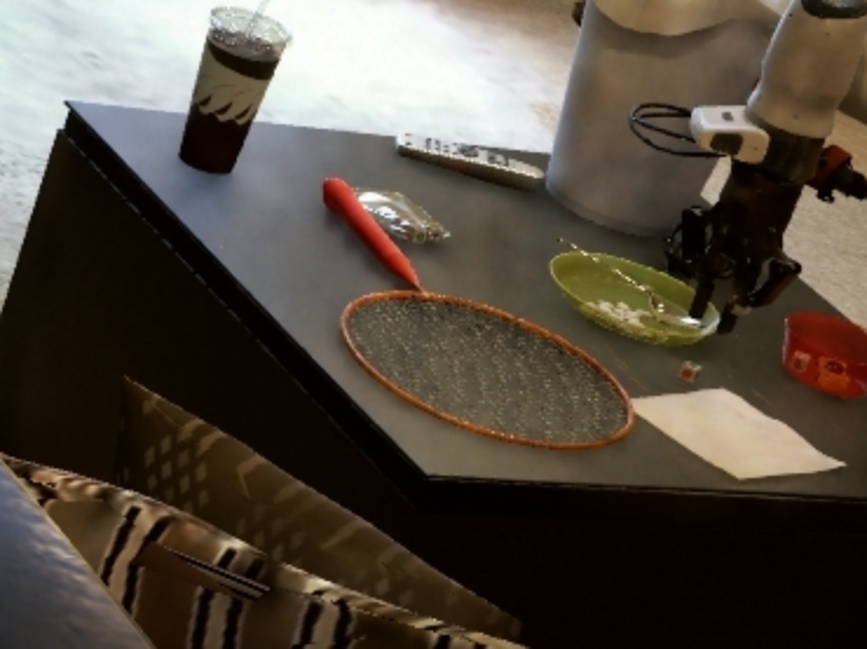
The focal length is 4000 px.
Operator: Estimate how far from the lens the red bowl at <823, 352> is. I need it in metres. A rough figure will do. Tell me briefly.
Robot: 4.1 meters or so.
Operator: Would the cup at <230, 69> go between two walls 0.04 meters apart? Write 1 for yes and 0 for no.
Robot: 0
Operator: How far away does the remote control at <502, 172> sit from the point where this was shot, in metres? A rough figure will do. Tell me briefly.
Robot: About 4.4 meters from the camera.
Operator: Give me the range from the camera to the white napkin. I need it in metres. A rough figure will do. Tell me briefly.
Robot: 3.9 meters or so.
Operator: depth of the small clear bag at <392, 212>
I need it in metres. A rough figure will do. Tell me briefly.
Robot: The depth is 4.1 meters.
